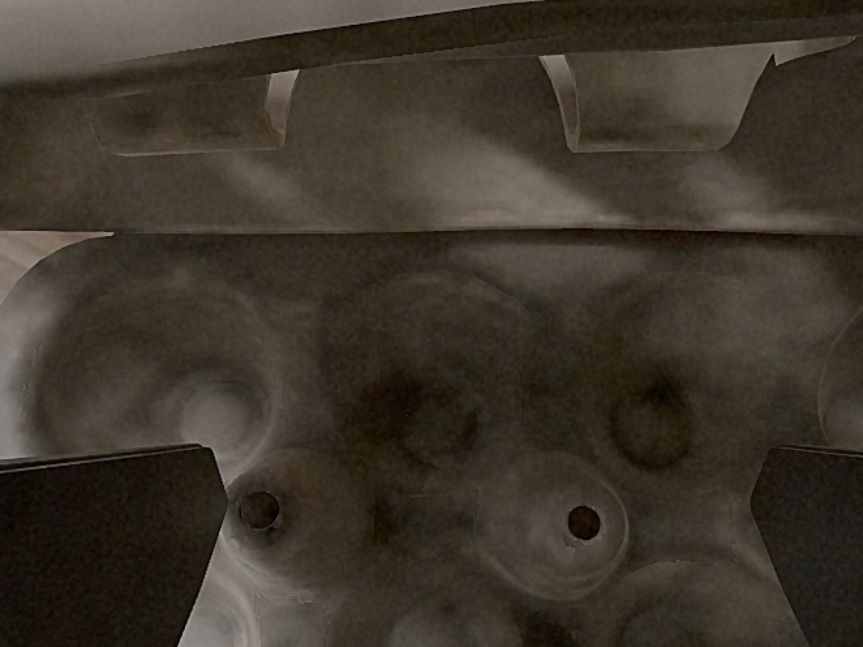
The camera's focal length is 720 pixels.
(1) How much do the fingers need to go left or right to get in line with point (858, 90)? Tell me briefly.
Solution: Best guess: 6.1 cm to the right.
(2) Tell the distance of the fingers tips to point (174, 167). Tell me briefly.
Solution: 7.5 cm.
(3) What's the approach-axis offset to point (858, 90) from the fingertips? Answer in a sentence.
Solution: It's 5.3 cm.
